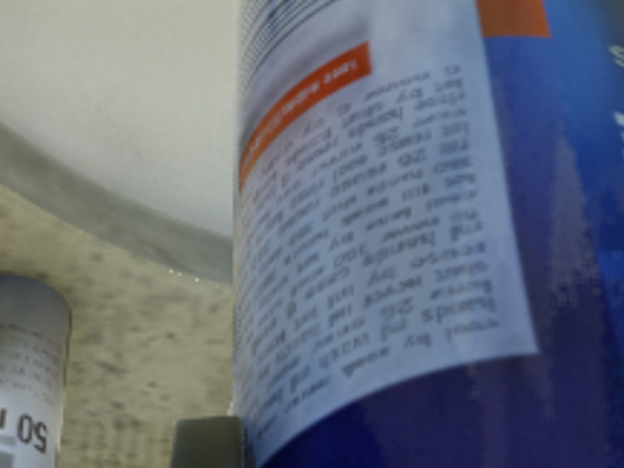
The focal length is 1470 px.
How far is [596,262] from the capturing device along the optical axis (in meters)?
0.147

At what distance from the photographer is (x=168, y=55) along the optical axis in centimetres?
44.3

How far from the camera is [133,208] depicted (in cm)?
42.0

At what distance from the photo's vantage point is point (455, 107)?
161mm

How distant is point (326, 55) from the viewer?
177mm

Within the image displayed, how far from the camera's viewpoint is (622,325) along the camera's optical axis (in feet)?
0.466

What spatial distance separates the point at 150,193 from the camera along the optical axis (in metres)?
0.430

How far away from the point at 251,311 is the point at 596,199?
41mm

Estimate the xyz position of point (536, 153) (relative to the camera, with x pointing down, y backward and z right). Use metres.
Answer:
(-0.009, -0.156, 0.024)

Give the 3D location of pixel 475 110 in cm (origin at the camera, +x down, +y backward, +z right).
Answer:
(-1.4, -16.0, 1.8)

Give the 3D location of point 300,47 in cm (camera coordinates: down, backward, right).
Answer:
(-2.3, -18.2, -0.1)

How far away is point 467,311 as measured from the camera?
0.143 meters

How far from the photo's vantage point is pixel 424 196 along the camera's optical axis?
0.154 m
